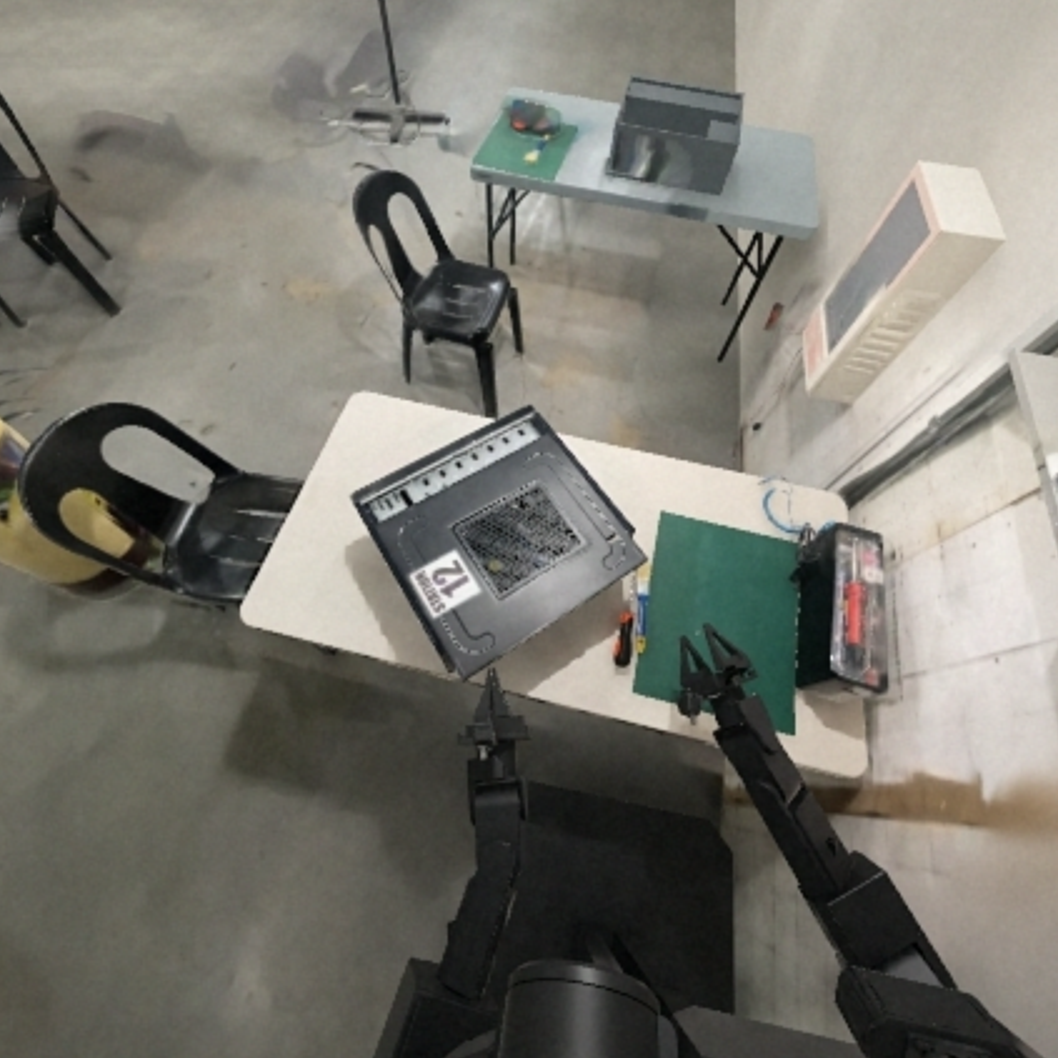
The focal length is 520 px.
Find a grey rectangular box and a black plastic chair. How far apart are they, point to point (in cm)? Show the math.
Grey rectangular box: pixel (644, 148), depth ≈ 170.6 cm
Black plastic chair: pixel (63, 453), depth ≈ 116.9 cm
Offset across the image ≈ 177.5 cm
Depth offset = 170.6 − 116.9 = 53.7 cm
Distance = √(offset across the image² + depth offset²) = √(177.5² + 53.7²) = 185.4 cm
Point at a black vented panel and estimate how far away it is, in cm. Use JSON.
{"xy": [473, 646], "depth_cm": 83.9}
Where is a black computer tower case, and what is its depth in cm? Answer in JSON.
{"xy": [443, 473], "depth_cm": 104.5}
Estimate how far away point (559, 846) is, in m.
1.280
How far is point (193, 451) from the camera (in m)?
1.415
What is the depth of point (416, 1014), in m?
0.561
